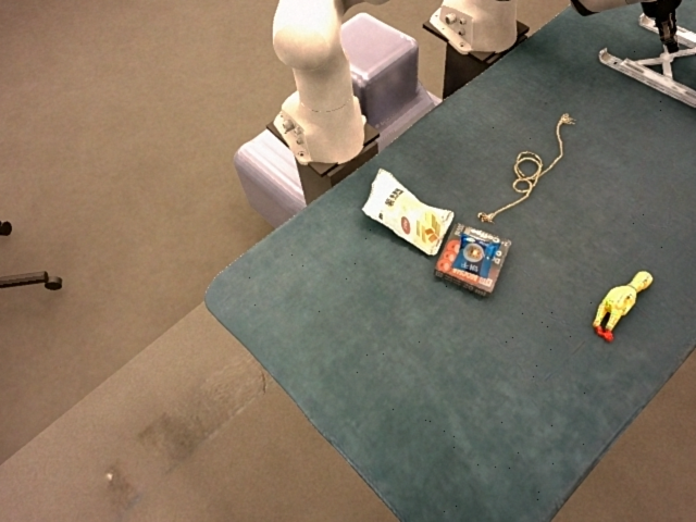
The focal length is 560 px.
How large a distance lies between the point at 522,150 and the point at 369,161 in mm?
329

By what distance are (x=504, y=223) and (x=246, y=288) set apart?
0.522 meters

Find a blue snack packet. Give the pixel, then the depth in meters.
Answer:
(483, 256), 1.039 meters

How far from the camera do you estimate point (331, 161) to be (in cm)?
121.9

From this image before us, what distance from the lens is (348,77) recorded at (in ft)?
3.558

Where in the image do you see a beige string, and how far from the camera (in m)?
[525, 179], 1.159 m

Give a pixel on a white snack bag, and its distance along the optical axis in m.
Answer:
(394, 199), 1.102 m

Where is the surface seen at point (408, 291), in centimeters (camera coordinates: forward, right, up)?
(105.5, 11.3, -5.8)

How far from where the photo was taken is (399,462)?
35.36 inches

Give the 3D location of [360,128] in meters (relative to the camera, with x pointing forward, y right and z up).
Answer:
(1.227, 0.027, 0.288)

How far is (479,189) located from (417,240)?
192 mm

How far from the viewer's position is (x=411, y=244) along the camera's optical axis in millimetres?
1109

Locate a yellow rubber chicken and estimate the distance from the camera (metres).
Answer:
(618,303), 0.970 metres

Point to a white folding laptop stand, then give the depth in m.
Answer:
[673, 90], 1.239 m

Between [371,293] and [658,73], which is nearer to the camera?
[371,293]

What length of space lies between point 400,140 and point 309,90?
0.267m

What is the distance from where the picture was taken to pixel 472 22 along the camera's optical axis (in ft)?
4.302

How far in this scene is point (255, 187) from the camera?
5.755ft

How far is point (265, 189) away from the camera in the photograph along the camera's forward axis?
1.700 m

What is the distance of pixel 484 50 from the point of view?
136.2cm

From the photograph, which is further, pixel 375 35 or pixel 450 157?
pixel 375 35

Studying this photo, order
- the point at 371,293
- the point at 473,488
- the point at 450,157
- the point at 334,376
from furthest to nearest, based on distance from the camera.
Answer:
the point at 450,157 → the point at 371,293 → the point at 334,376 → the point at 473,488

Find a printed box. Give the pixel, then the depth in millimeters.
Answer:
(443, 263), 1047 millimeters
